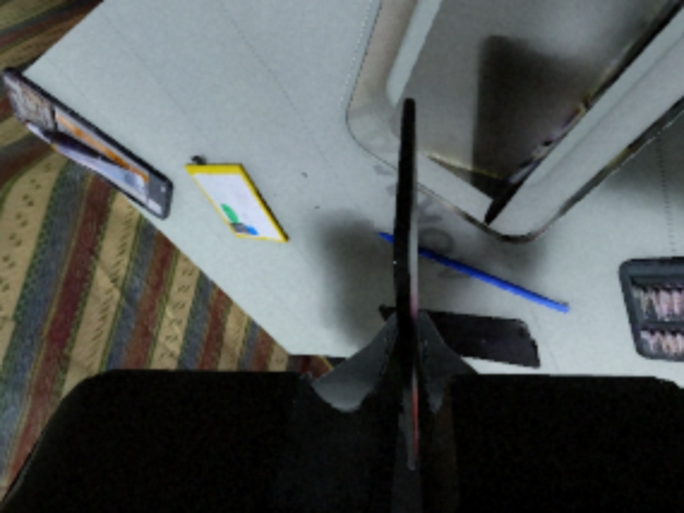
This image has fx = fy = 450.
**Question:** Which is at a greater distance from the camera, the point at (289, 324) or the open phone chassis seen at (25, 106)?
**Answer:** the point at (289, 324)

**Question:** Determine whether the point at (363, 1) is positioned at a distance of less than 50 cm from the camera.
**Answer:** yes

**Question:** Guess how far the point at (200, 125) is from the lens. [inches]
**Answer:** approx. 14 in

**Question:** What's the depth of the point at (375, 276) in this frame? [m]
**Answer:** approx. 0.39 m

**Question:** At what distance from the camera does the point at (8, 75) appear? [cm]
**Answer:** approx. 42 cm

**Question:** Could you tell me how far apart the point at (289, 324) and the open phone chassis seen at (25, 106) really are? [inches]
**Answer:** approx. 13 in

